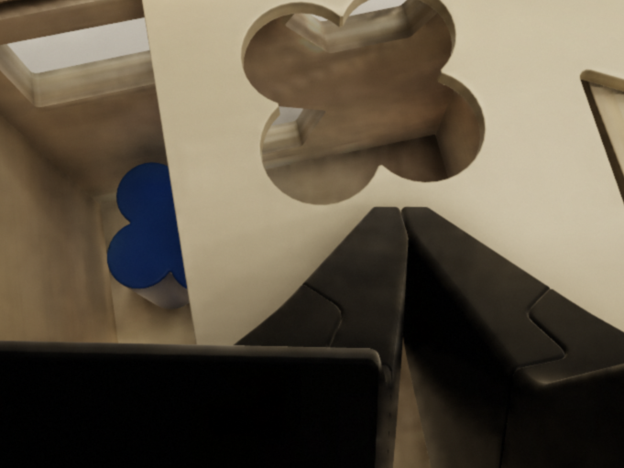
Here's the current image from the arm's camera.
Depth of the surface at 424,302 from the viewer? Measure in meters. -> 0.089 m
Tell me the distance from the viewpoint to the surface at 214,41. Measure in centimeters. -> 12.6 cm
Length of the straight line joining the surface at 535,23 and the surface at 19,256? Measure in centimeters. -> 12.4 cm
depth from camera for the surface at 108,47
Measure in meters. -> 0.263 m
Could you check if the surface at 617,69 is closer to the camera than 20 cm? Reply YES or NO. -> YES
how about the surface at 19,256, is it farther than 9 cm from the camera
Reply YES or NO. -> YES
